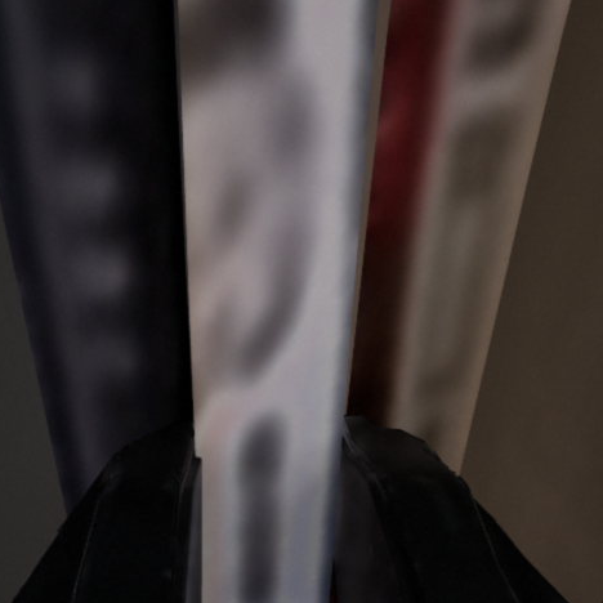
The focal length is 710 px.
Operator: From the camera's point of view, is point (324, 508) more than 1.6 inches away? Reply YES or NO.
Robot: YES.
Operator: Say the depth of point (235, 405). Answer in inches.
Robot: Around 2.6 inches.
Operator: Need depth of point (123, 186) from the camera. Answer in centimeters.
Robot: Around 7.4 centimeters.
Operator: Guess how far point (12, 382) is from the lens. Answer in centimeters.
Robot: Around 16.8 centimeters.
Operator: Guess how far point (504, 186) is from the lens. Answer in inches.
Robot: Around 3.2 inches.
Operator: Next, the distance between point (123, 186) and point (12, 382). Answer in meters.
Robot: Around 0.113 meters.
